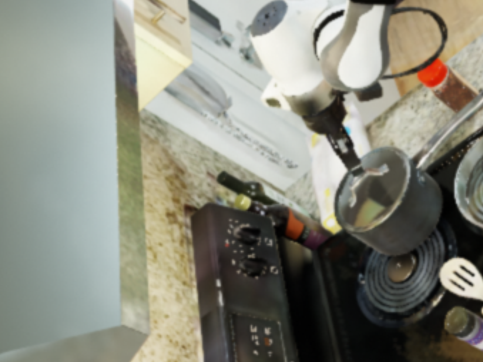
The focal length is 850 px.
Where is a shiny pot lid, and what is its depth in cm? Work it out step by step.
Location: (358, 200)
Edge pixels: (339, 222), (405, 155)
Apparent span = √((405 - 339)² + (222 - 155)²) = 94 px
True span ≈ 17.5 cm
Distance = focal length × true span / apparent span = 850 × 17.5 / 94 = 158.2 cm
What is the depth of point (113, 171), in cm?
82.8
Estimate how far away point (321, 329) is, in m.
1.64
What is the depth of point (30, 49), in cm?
96.4
